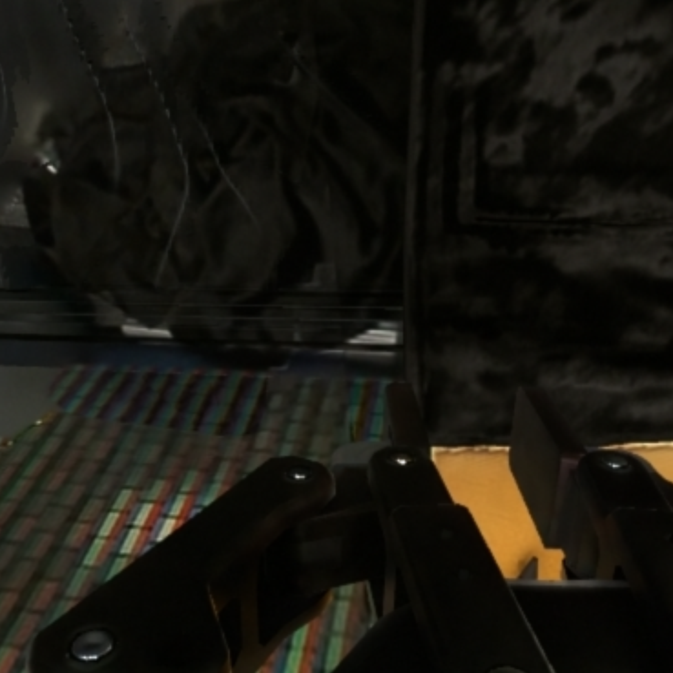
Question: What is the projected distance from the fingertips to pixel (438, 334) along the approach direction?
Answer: 5.8 cm

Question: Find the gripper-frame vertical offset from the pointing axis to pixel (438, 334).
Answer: 0.3 cm up

